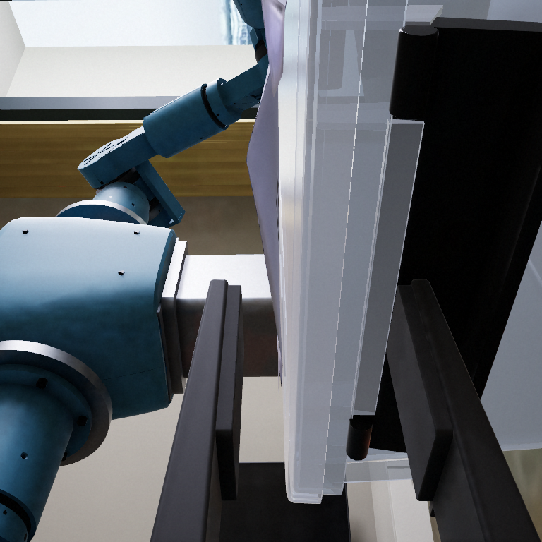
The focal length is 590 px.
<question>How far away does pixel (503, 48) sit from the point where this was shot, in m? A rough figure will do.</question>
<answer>0.11m</answer>
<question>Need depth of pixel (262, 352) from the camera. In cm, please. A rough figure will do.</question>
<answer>74cm</answer>
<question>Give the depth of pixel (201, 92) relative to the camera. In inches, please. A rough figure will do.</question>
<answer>38in</answer>
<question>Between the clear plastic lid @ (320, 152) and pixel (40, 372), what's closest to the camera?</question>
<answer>The clear plastic lid @ (320, 152)</answer>
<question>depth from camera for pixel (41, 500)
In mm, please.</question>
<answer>543mm</answer>
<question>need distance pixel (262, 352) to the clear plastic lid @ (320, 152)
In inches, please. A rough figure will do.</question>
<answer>25in</answer>
